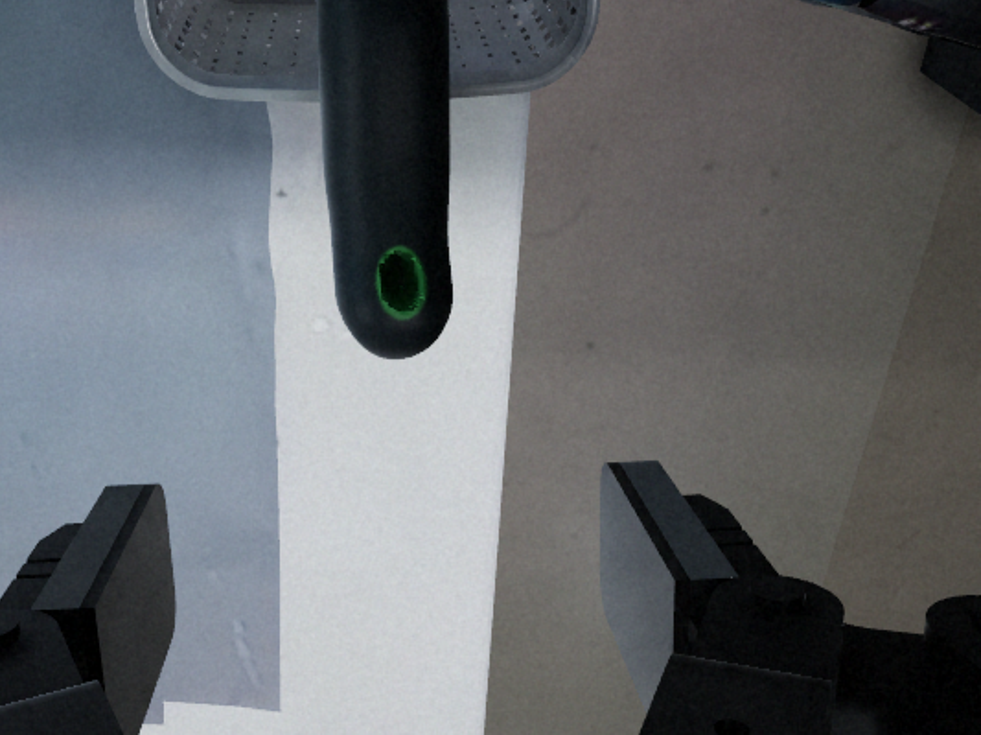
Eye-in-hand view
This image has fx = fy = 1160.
(1) fingers to the garden trowel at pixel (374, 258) how far
Roughly is fine.
Solution: 9 centimetres.
(2) fingers to the spot at pixel (10, 129) how far
Roughly is fine.
Solution: 22 centimetres.
(3) fingers to the spot at pixel (341, 220) how far
Roughly is fine.
Solution: 10 centimetres.
